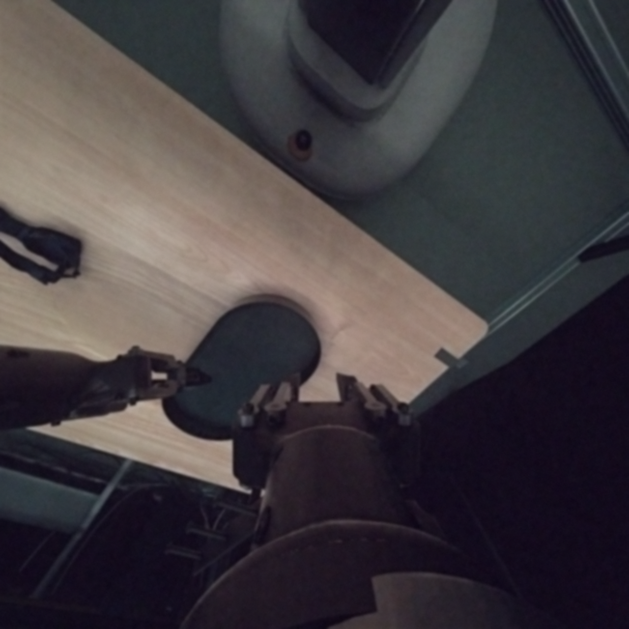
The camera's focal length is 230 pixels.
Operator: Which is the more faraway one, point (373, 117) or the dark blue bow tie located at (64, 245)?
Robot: Of point (373, 117) and the dark blue bow tie located at (64, 245), the one with the larger depth is point (373, 117).
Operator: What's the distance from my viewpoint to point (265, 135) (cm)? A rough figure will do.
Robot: The camera's distance to point (265, 135) comes out to 55 cm.
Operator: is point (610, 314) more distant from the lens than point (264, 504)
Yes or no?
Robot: yes
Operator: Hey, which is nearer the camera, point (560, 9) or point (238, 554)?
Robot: In this photo, of point (560, 9) and point (238, 554), the one closer to the camera is point (560, 9).
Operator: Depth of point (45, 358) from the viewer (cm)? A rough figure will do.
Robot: Point (45, 358) sits 14 cm from the camera.
